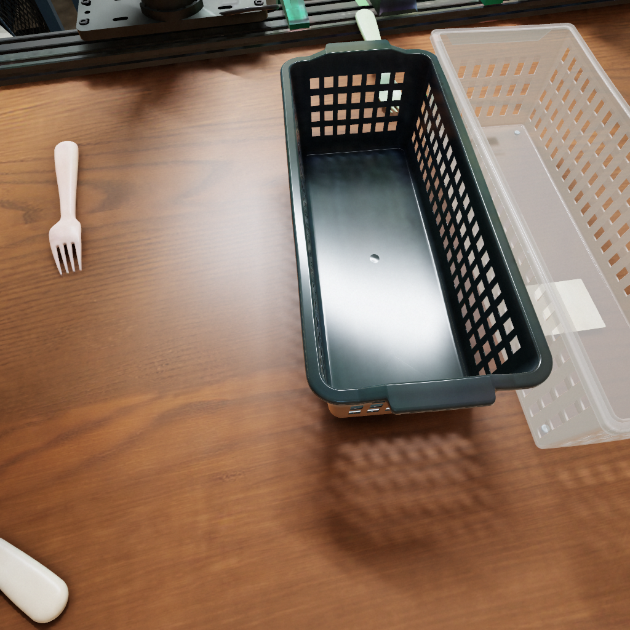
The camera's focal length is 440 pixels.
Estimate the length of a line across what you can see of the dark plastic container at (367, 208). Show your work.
Real span ~ 12.8 cm
Edges: (293, 234), (498, 217)
Span in pixels = sqrt((498 - 293)**2 + (234 - 217)**2) = 206 px
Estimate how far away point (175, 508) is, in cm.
27.8
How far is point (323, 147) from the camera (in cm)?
42.2
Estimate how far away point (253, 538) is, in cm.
26.9
